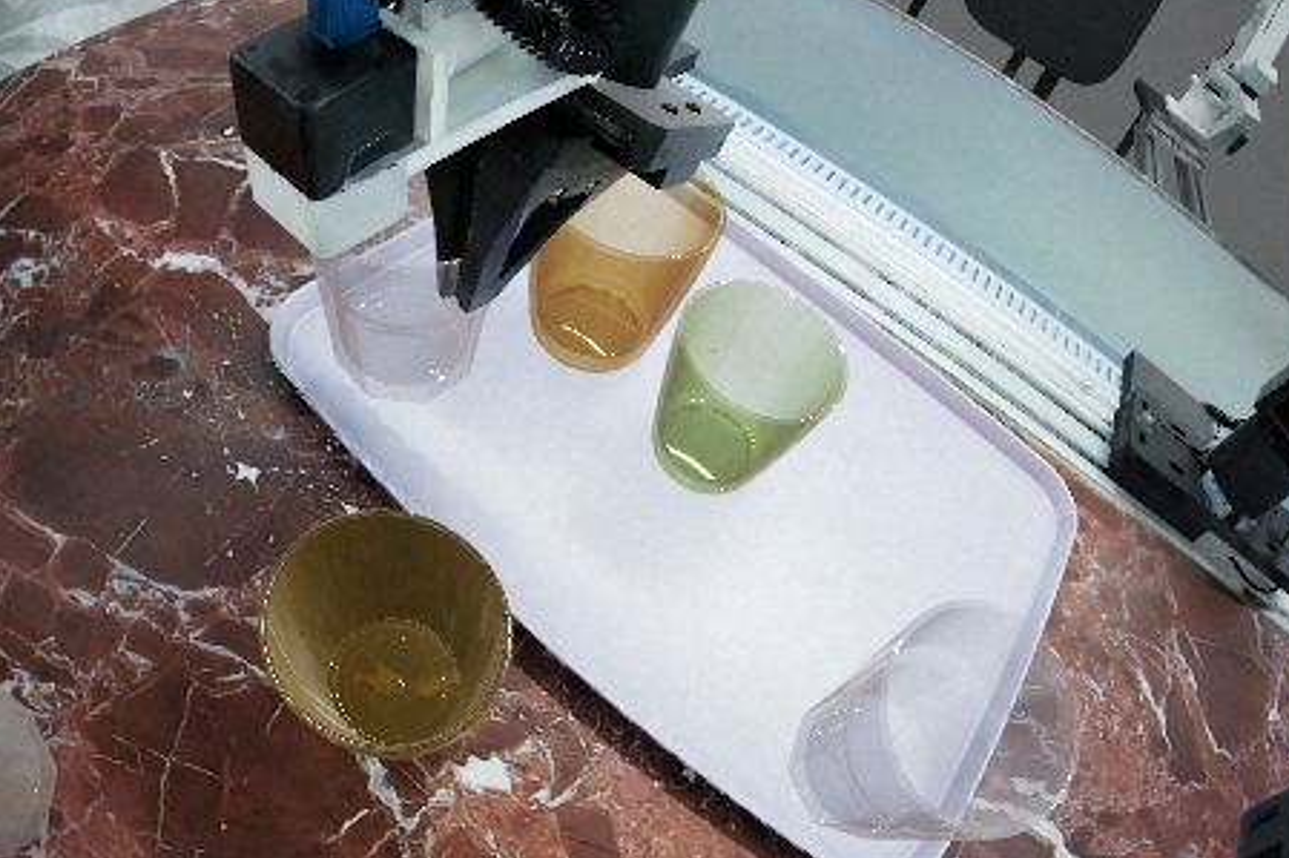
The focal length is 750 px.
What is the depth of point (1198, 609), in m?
0.386
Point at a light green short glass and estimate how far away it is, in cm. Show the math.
Location: (779, 365)
Edges: (657, 457), (809, 305)
Span in the image = sqrt((809 - 657)^2 + (457 - 305)^2) = 215 px
Real span ≈ 9.4 cm
Depth = focal length * real span / span in the image = 750 * 9.4 / 215 = 32.8 cm
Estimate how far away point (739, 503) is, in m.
0.339
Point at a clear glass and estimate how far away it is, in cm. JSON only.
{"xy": [960, 753], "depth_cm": 25.3}
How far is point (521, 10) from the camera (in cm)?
15.2
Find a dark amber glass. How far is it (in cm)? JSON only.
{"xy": [343, 655], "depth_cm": 23.7}
